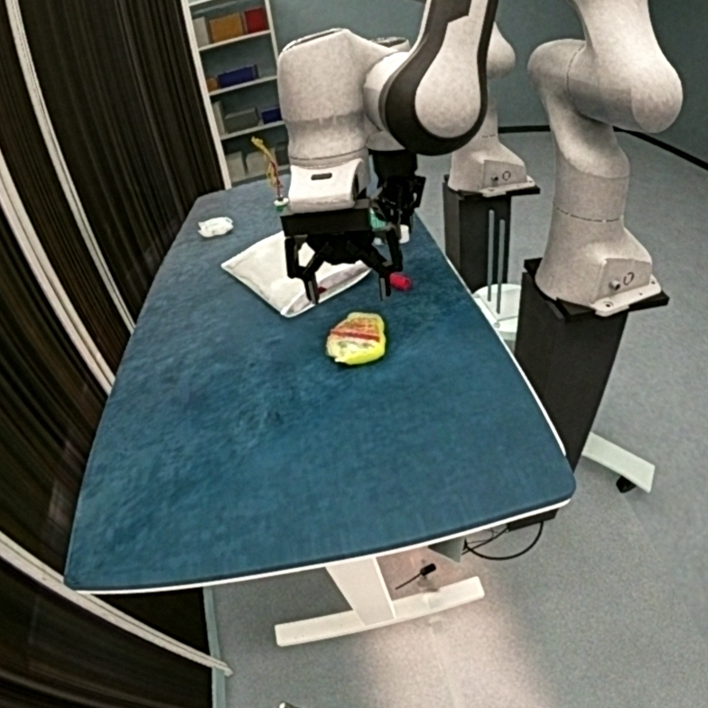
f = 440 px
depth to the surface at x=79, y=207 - 1059 millimetres
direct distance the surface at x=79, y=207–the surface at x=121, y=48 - 509 millimetres
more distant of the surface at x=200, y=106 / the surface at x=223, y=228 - the surface at x=200, y=106
